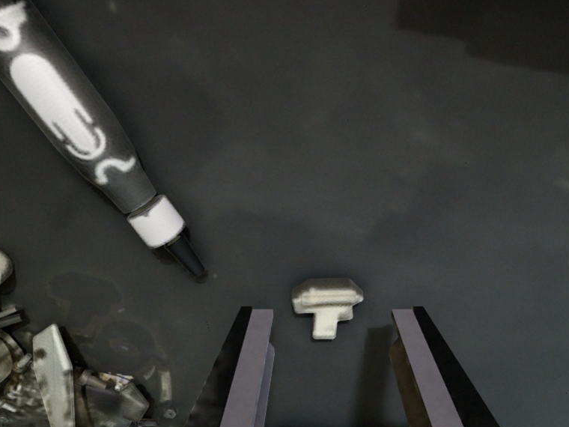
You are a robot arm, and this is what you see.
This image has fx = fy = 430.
The spot at pixel column 405, row 204 and the white angular strip at pixel column 57, row 398 sit about 173 millimeters from each other.
Measured from the camera, the white angular strip at pixel column 57, row 398 is 195 millimeters away.
The camera's distance to the spot at pixel column 396, row 37 comes out to 143 millimeters.
In the comparison between the spot at pixel column 23, row 346 and the spot at pixel column 294, row 30, the closer to the camera is the spot at pixel column 294, row 30.
